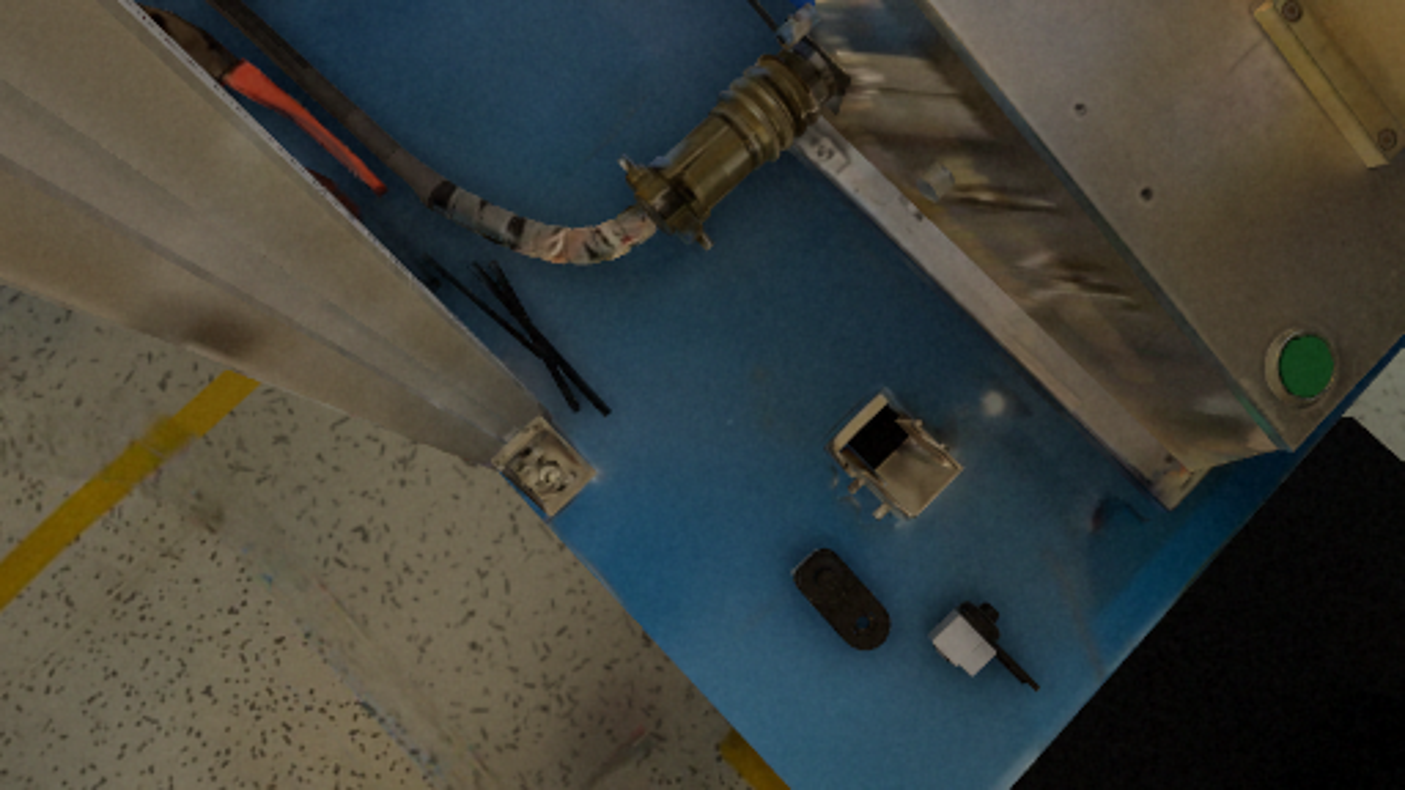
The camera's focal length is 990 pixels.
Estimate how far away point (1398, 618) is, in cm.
110.6
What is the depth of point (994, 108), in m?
0.385
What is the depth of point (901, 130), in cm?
45.7
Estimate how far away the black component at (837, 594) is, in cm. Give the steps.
Real size ≈ 5.6 cm
Opposite edges: (804, 557), (882, 644)
Size in the image = √((882 − 804)² + (644 − 557)²) = 117 px
Depth = focal length × real size / size in the image = 990 × 5.6 / 117 = 47.4 cm
